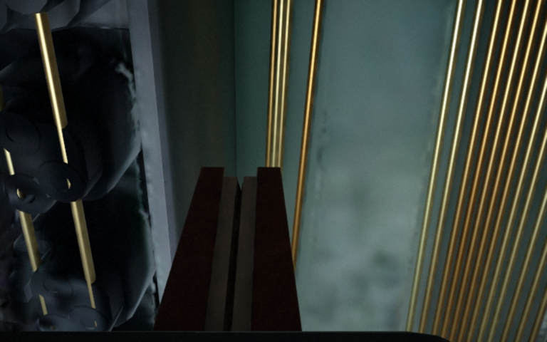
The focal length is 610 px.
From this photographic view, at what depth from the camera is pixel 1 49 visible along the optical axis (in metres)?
0.154

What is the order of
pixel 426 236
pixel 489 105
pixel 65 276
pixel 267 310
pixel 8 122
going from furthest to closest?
pixel 426 236, pixel 489 105, pixel 65 276, pixel 8 122, pixel 267 310

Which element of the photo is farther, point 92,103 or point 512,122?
point 512,122

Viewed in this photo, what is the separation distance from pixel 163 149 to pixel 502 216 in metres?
0.115

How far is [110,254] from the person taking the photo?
6.10 inches

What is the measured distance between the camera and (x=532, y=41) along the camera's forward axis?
16.1cm

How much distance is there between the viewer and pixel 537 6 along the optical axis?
0.157 metres

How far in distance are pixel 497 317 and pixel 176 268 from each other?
0.170 metres

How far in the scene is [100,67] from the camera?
0.143 m

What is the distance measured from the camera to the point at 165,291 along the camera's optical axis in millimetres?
69

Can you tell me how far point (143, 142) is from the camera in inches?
5.00

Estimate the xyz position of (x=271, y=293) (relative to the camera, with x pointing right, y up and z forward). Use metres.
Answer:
(0.000, -0.014, 0.069)

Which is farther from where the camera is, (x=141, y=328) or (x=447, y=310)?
(x=447, y=310)

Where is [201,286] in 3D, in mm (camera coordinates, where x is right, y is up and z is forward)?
(-8, -13, 70)

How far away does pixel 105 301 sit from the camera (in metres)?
0.151

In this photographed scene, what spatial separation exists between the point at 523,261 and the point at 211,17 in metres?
0.127

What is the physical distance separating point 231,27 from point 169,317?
0.121 meters
